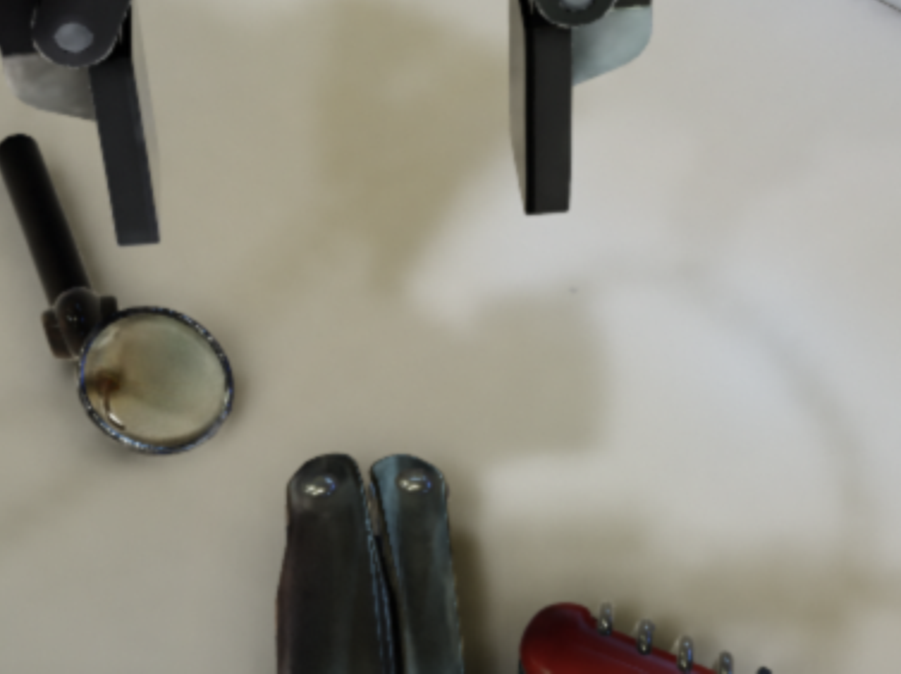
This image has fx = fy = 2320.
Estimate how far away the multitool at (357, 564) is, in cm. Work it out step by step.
Physical size ~ 3.1 cm
Edge pixels: (282, 564), (453, 564)
Size in pixels = 453 - 282 = 171 px
Distance from the camera = focal length * physical size / size in pixels = 2320 * 3.1 / 171 = 42.1 cm
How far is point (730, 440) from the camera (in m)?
0.460
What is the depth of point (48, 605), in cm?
43.8
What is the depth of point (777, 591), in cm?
43.2
